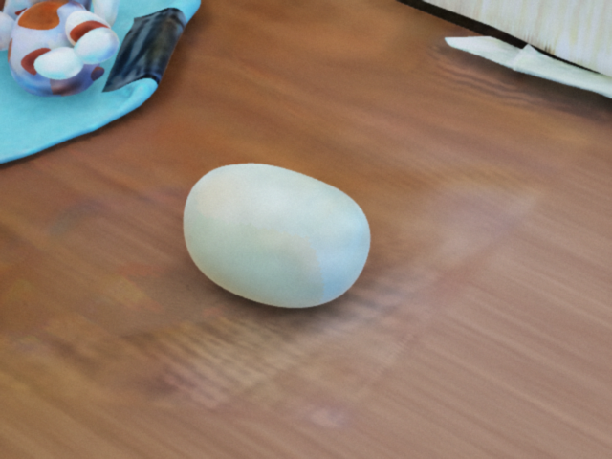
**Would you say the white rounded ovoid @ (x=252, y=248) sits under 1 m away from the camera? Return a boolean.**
True

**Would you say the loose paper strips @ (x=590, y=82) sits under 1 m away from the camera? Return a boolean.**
True

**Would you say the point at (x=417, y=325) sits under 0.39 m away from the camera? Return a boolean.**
False

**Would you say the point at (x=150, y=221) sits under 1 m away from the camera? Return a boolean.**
True

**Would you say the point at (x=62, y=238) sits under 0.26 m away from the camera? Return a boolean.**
False

